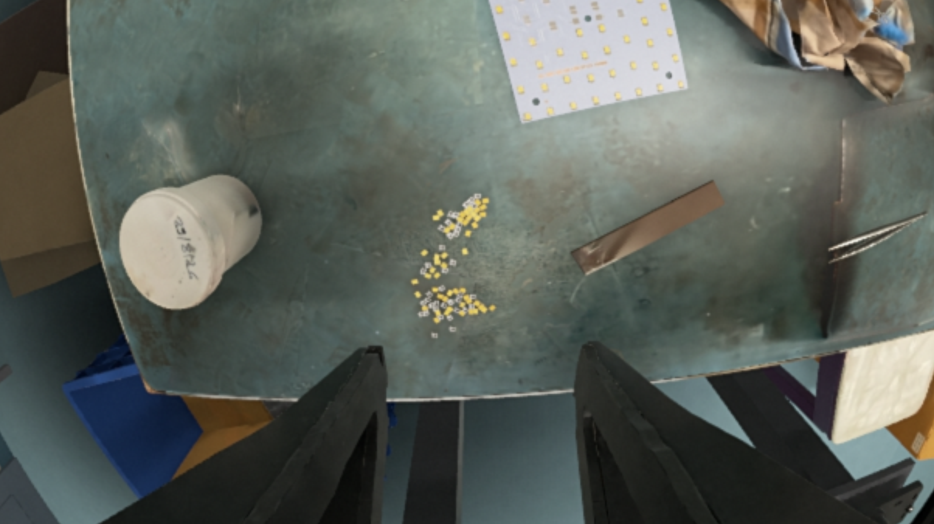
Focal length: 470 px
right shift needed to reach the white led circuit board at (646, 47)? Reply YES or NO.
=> YES
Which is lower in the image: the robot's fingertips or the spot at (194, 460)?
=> the spot at (194, 460)
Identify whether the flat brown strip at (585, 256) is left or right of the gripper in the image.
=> right
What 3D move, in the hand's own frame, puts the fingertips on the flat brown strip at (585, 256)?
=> right by 6.2 cm; down by 7.2 cm; forward by 16.3 cm
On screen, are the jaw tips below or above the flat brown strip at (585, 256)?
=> below
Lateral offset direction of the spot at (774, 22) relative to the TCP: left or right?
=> right
